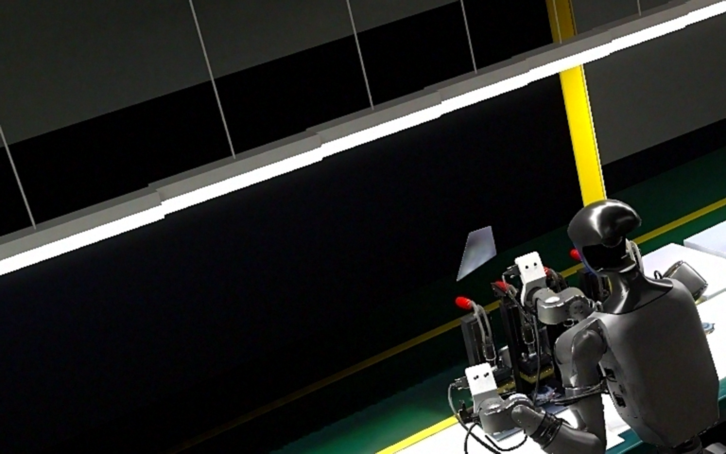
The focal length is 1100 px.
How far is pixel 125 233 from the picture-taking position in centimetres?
208.3

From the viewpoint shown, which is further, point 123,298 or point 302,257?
point 302,257

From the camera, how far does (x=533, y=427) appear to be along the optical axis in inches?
79.02

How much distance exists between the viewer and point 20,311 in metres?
2.023

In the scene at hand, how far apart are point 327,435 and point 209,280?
0.587m

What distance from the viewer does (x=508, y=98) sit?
7.926ft

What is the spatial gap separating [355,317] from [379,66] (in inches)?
42.28

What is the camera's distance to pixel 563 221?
2.554 metres

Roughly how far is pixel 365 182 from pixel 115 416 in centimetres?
69.2

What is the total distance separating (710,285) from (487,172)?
76.7 centimetres

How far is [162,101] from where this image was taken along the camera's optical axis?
2065 millimetres

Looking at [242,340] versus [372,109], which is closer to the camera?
[372,109]

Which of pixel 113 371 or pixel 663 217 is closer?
pixel 113 371

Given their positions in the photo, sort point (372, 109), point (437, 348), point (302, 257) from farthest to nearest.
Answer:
1. point (437, 348)
2. point (302, 257)
3. point (372, 109)

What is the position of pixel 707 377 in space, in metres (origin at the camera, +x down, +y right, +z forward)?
(0.289, 0.659, 2.096)

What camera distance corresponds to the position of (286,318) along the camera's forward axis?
227.6 centimetres

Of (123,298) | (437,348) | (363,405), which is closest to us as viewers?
(123,298)

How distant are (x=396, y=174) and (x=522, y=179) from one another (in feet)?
1.068

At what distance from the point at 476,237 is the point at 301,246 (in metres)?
0.427

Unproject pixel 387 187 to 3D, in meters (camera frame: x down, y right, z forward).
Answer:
(-0.083, 0.051, 2.322)

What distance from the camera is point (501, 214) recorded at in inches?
97.22

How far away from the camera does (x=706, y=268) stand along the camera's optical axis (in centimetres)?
290.1

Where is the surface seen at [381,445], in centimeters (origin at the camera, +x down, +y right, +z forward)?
(49.1, 4.2, 247.1)
